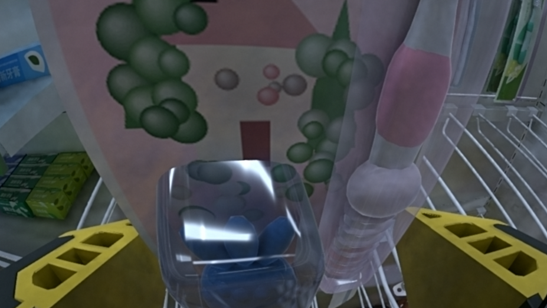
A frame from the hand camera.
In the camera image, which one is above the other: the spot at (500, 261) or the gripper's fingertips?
The gripper's fingertips
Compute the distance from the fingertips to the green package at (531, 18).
Around 449 mm
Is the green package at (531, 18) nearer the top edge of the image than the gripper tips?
Yes
